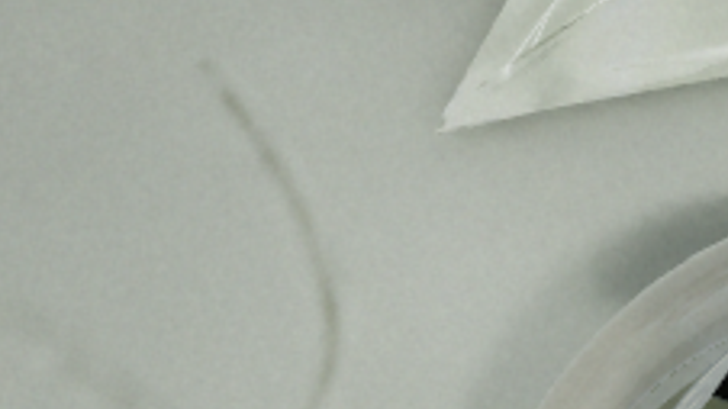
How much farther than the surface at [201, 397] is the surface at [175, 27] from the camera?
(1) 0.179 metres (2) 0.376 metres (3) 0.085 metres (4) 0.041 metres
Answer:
4
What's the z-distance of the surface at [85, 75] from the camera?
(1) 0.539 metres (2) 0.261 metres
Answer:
2
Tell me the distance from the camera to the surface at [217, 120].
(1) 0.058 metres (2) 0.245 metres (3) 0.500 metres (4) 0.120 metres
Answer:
2
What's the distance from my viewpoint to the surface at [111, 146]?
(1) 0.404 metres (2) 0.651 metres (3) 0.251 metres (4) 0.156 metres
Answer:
3
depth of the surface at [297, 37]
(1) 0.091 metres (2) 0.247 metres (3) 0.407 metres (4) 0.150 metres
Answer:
2
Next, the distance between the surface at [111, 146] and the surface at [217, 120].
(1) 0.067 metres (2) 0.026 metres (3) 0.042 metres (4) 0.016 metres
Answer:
2
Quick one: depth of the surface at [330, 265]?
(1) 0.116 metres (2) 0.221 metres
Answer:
2
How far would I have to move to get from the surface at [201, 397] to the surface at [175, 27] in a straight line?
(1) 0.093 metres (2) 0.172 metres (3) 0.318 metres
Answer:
1
